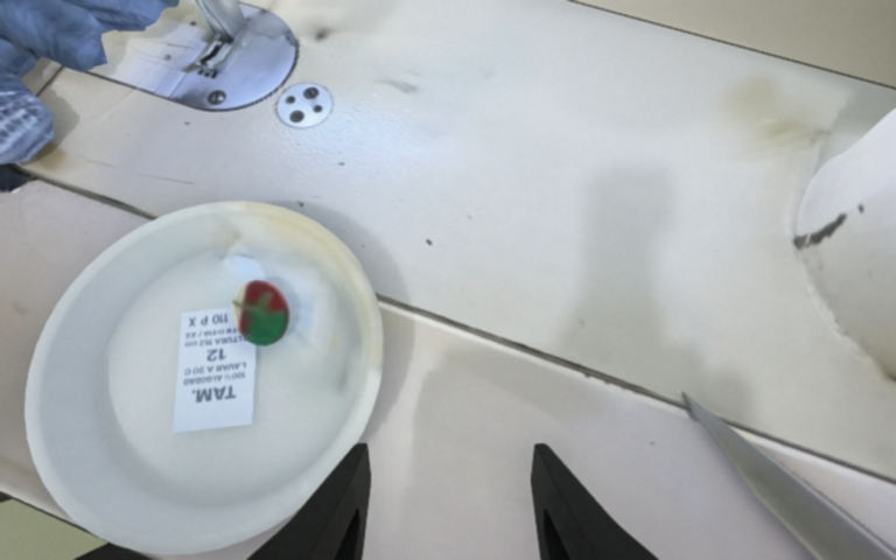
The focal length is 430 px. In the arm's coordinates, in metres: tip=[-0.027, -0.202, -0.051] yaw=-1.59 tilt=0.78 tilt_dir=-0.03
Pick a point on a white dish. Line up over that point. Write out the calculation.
White dish: pixel (137, 307)
Where the gripper would land: (448, 454)
Error right in the image ≈ -0.115 m
Error up in the image ≈ 0.050 m
Image right, in the arm's axes = (cos(yaw), sin(yaw)) = (cos(-1.59), sin(-1.59)) = (-0.019, -1.000)
Image up, in the arm's axes = (-sin(yaw), cos(yaw)) = (1.000, -0.019)
Move = error right * image right + error up * image up = -0.115 * (-0.019, -1.000) + 0.050 * (1.000, -0.019) = (0.052, 0.114) m
New position = tip + move = (-0.027, -0.202) + (0.052, 0.114) = (0.025, -0.088) m
Distance to move = sqrt(0.052^2 + 0.114^2) = 0.125 m
Lined up to begin with (within 0.02 m)? 0.125 >= 0.02, so no
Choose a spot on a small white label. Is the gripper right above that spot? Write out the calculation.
Small white label: pixel (209, 341)
Where the gripper would land: (448, 454)
Error right in the image ≈ -0.086 m
Error up in the image ≈ 0.037 m
Image right, in the arm's axes = (cos(yaw), sin(yaw)) = (cos(-1.59), sin(-1.59)) = (-0.019, -1.000)
Image up, in the arm's axes = (-sin(yaw), cos(yaw)) = (1.000, -0.019)
Move = error right * image right + error up * image up = -0.086 * (-0.019, -1.000) + 0.037 * (1.000, -0.019) = (0.039, 0.085) m
New position = tip + move = (-0.027, -0.202) + (0.039, 0.085) = (0.012, -0.117) m
Distance to move = sqrt(0.039^2 + 0.085^2) = 0.094 m
Lined up (within 0.02 m)? 0.094 >= 0.02, so no
